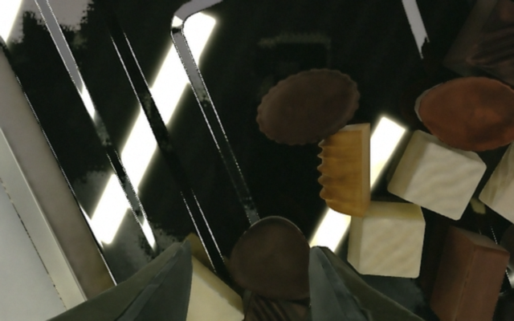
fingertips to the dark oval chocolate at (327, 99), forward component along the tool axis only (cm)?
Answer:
Roughly 4.7 centimeters.
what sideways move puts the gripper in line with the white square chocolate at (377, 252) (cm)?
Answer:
Looks like 4.7 centimeters to the right.
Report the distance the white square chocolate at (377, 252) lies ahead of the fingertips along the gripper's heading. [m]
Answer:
Around 0.016 meters forward.
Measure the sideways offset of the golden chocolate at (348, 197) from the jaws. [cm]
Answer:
That's 3.5 centimeters to the right.
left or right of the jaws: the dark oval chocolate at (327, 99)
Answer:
Right, as far as I can tell.
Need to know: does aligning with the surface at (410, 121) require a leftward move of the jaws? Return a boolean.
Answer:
false
